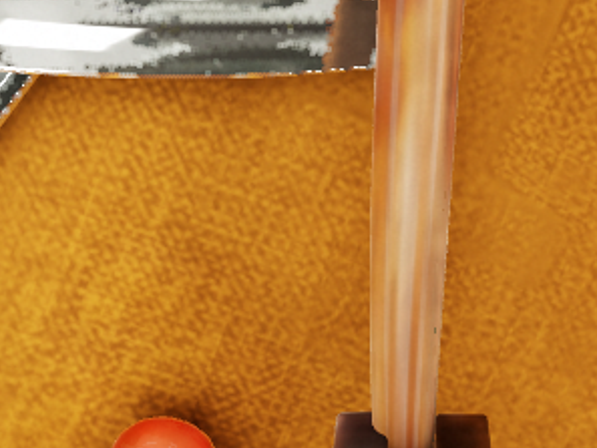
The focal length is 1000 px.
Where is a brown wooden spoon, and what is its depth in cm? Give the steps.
Location: (433, 19)
Edge pixels: (374, 115), (455, 119)
Span in pixels = sqrt((455 - 374)^2 + (119 - 115)^2) = 81 px
Real span: about 1.1 cm
Depth = focal length * real span / span in pixels = 1000 * 1.1 / 81 = 13.6 cm
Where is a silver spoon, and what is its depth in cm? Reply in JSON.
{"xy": [212, 25], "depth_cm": 15.8}
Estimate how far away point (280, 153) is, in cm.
17.0
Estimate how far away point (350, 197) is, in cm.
17.1
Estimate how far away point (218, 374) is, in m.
0.175
